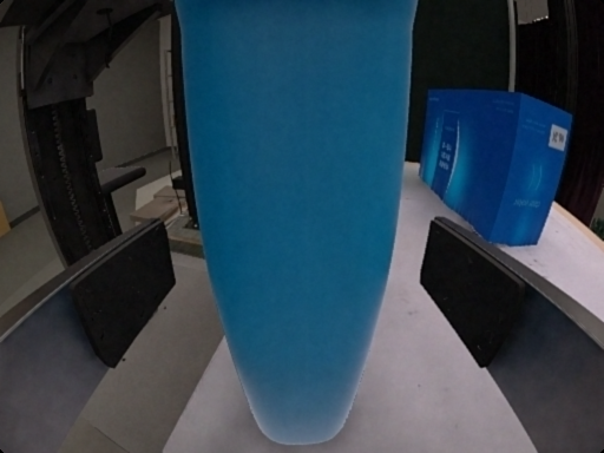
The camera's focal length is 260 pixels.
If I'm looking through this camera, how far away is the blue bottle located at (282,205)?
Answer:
1.4 inches
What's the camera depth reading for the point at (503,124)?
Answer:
7.6 inches
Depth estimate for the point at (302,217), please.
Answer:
1.4 inches
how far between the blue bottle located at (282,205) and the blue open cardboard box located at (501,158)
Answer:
10.8 inches
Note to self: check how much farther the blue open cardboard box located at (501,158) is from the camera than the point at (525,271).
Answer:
6.4 inches
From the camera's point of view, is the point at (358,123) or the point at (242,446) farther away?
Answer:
the point at (242,446)
